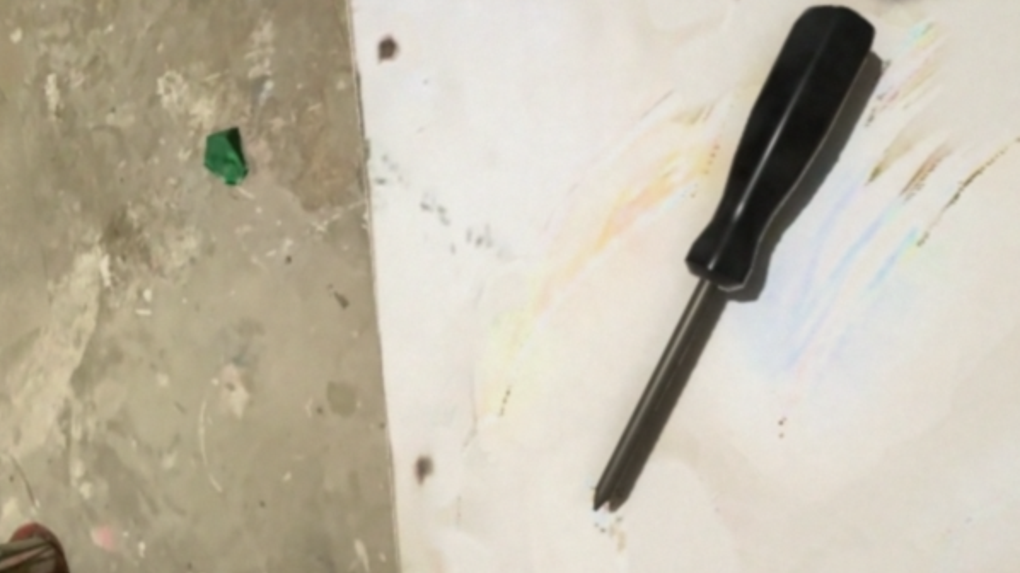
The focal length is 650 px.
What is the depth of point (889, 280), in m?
0.204
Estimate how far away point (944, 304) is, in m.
0.199
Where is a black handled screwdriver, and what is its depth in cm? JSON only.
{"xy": [845, 43], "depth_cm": 18.7}
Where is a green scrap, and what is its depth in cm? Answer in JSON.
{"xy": [217, 157], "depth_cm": 65.9}
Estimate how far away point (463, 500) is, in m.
0.252
